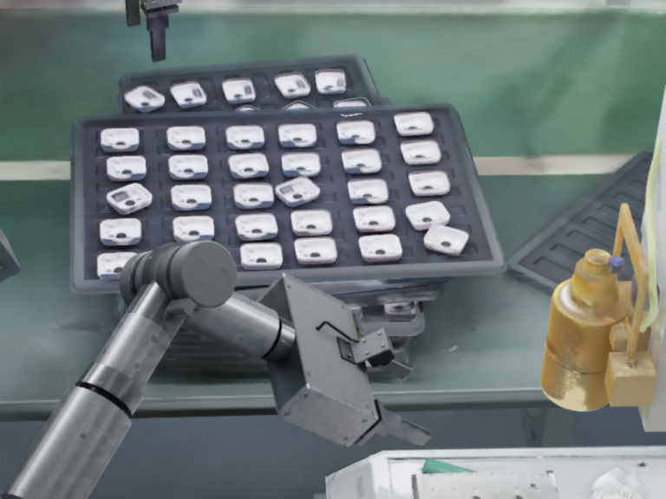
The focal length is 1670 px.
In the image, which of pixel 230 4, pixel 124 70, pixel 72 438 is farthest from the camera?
pixel 230 4

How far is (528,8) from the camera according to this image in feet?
7.858

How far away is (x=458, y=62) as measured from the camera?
2272 millimetres

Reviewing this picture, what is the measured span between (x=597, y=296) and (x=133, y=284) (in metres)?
0.395

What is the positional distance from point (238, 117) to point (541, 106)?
1.481 ft

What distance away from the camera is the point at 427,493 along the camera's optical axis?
61.29 inches

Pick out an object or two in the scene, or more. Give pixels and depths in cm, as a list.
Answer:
- white component (443, 236): 178.5 cm

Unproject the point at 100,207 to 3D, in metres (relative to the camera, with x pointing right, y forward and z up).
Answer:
(-0.252, 1.811, 0.045)

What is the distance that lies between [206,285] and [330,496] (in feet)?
1.201

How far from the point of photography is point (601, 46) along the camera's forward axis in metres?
2.316

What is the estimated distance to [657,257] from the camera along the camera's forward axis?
1.407 m

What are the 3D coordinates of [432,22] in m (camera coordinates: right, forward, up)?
(0.140, 2.355, 0.319)

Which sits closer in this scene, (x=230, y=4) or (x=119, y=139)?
(x=119, y=139)

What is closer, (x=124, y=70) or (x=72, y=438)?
(x=72, y=438)

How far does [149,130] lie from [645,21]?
813 mm

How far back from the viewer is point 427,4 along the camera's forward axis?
2395mm

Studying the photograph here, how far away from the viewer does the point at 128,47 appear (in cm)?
228.3

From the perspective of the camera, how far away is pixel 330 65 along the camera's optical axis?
2079 millimetres
